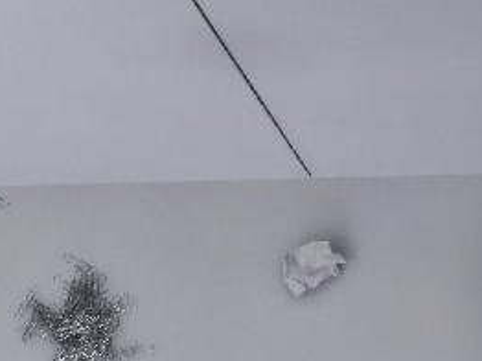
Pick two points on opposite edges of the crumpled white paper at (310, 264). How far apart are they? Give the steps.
Physical size: about 6.2 cm
Endpoints: (283, 279), (332, 253)
Apparent size = sqrt((332 - 283)^2 + (279 - 253)^2) = 55 px
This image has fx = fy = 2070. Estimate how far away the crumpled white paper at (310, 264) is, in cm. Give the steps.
Distance from the camera = focal length * physical size / apparent size = 2070 * 6.2 / 55 = 233.3 cm
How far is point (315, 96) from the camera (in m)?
1.622
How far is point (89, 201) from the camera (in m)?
2.410
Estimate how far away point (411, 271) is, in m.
2.265
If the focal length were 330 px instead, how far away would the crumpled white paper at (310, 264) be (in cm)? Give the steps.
Distance from the camera = focal length * physical size / apparent size = 330 * 6.2 / 55 = 37.2 cm
